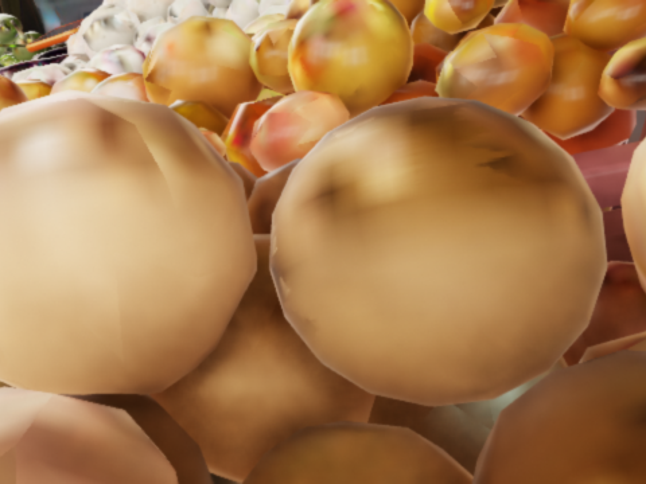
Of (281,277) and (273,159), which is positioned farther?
(273,159)

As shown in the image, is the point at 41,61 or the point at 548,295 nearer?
the point at 548,295

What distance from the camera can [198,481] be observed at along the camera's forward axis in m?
0.112

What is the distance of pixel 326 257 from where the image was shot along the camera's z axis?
9.4 centimetres

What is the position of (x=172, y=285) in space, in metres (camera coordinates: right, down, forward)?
(-0.023, 0.007, 0.099)

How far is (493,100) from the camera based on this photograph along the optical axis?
23.2 centimetres

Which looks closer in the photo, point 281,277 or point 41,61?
point 281,277

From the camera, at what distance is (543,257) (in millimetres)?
92

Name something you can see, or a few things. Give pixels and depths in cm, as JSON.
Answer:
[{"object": "onion", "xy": [502, 218], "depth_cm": 9.0}]

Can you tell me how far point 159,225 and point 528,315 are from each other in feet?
0.182

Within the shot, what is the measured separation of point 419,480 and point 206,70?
21.7 centimetres

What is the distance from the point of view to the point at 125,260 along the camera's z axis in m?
0.094

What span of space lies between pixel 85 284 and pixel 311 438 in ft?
0.168

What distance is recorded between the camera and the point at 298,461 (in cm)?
11.1

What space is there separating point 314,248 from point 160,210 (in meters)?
0.024

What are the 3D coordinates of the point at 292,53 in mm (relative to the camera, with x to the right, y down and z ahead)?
(-12, -73, 249)

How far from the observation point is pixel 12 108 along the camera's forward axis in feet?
0.357

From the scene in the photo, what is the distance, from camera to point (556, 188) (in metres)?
0.096
